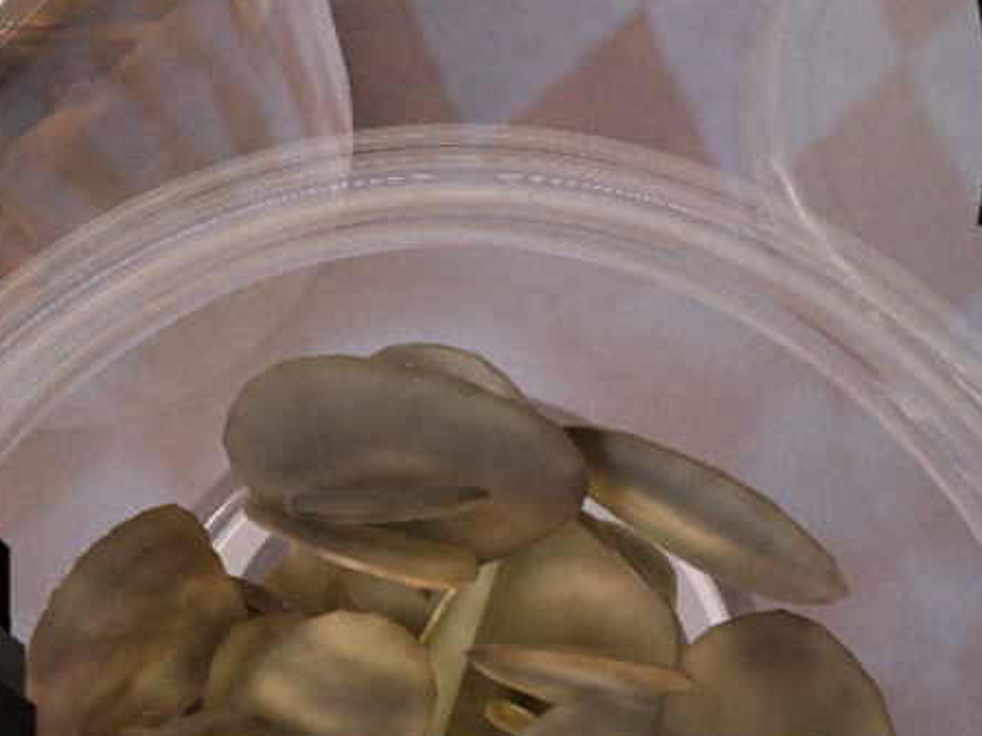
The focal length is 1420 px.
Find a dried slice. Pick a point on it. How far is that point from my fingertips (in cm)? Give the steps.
Where the fingertips would meet: at (455, 729), depth ≈ 10.6 cm
Dried slice: at (347, 688), depth ≈ 13.2 cm
Ahead = object depth − fingertip depth = 13.2 − 10.6 = 2.6 cm
Right of the fingertips ≈ -0.9 cm
Down from the fingertips ≈ 0.5 cm
Straight-line distance = √(ahead² + right² + down²) = √(2.6² + (-0.9)² + 0.5²) = 2.8 cm
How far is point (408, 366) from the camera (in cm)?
13.4
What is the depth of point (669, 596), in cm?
17.7
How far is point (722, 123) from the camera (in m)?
0.20
